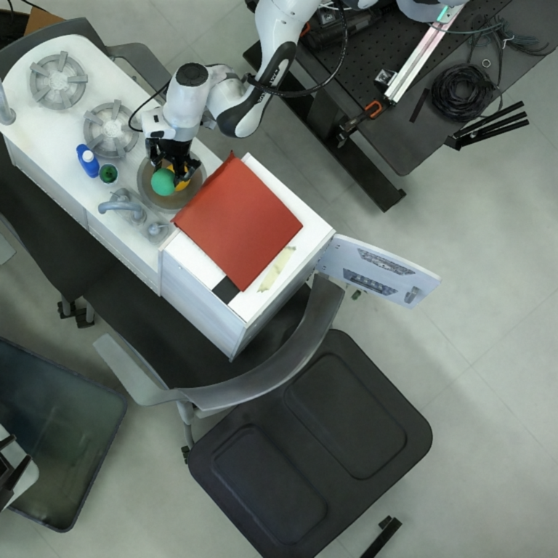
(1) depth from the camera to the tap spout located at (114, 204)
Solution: 4.36 m.
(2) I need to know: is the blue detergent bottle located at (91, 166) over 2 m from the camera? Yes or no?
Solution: Yes.
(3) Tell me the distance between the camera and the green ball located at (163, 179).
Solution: 4.45 m.
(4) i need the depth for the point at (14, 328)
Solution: 5.34 m.
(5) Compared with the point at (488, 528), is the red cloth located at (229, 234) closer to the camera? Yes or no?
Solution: Yes.
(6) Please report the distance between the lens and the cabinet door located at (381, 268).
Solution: 4.28 m.
